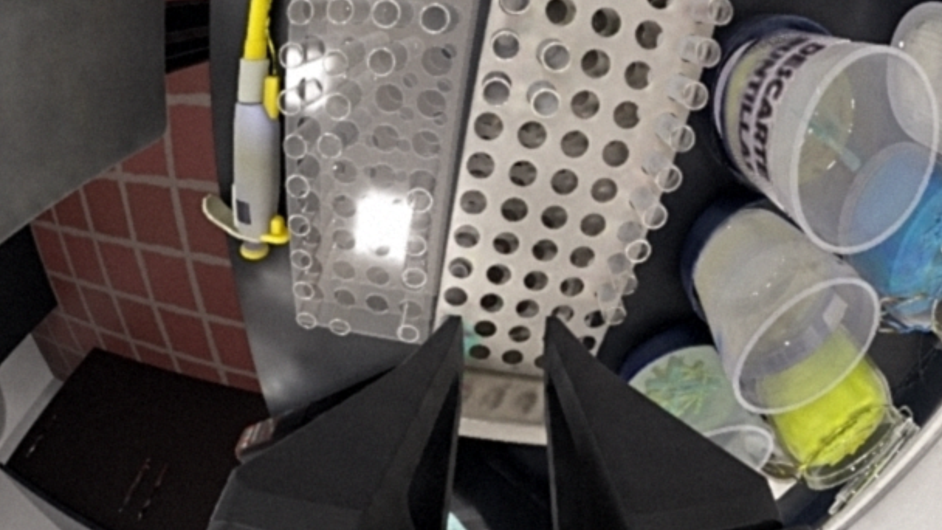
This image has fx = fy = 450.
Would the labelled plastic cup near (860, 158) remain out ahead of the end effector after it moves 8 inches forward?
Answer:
Nope.
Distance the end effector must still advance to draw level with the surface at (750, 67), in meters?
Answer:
0.116 meters.
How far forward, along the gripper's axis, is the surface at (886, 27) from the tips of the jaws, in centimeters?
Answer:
16.2 centimeters.
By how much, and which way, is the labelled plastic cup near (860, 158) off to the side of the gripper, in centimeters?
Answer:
20.4 centimeters right.
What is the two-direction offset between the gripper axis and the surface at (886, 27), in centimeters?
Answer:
26.2 centimeters right and 11.0 centimeters up.
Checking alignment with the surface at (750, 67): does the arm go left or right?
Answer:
Right.
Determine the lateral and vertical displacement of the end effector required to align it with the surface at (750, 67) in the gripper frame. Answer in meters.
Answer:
0.120 meters right and 0.063 meters up.
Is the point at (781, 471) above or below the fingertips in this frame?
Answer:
Below.
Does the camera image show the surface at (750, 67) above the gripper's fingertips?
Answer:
Yep.
